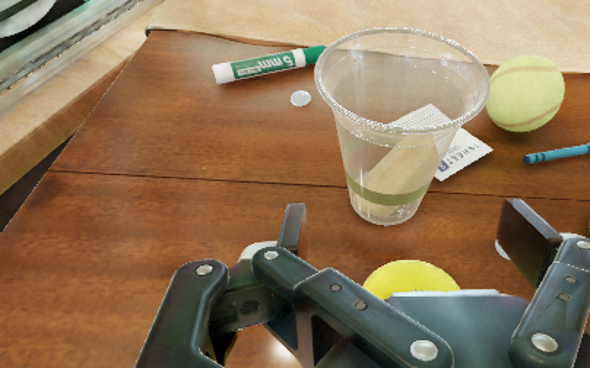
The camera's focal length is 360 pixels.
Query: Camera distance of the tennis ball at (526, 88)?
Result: The tennis ball at (526, 88) sits about 0.27 metres away.
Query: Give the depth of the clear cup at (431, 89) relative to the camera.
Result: About 0.23 metres.
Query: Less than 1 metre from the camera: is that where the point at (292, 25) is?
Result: yep
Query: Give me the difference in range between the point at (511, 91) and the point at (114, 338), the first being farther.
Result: My estimate is 0.04 metres.
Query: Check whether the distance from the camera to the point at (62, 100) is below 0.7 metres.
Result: yep
